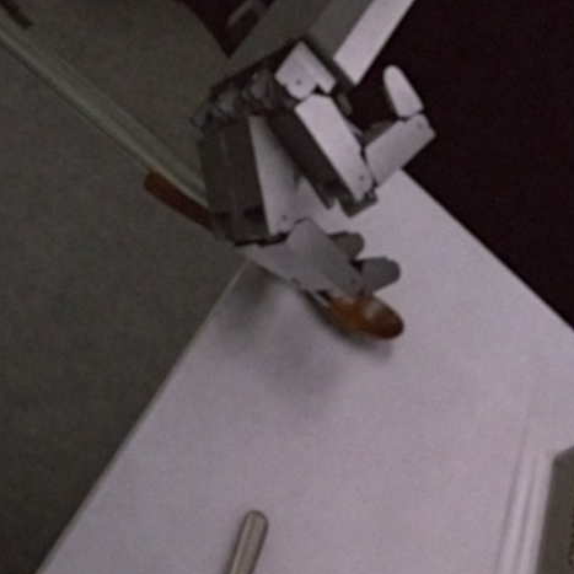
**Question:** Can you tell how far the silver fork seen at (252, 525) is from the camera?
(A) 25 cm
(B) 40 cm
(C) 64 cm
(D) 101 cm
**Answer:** (B)

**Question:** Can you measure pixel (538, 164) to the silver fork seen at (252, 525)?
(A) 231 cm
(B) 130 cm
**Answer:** (B)

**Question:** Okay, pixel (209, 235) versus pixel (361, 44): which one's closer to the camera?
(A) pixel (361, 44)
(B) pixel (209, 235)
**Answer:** (A)

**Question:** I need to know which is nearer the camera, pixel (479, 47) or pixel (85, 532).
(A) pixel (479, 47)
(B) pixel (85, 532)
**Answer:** (B)

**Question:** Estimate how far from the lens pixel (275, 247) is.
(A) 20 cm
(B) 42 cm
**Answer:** (B)

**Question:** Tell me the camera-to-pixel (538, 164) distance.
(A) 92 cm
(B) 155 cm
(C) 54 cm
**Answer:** (B)

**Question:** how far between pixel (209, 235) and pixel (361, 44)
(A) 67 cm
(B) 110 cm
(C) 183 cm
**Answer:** (B)

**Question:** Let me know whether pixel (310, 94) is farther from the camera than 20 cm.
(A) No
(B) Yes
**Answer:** (B)

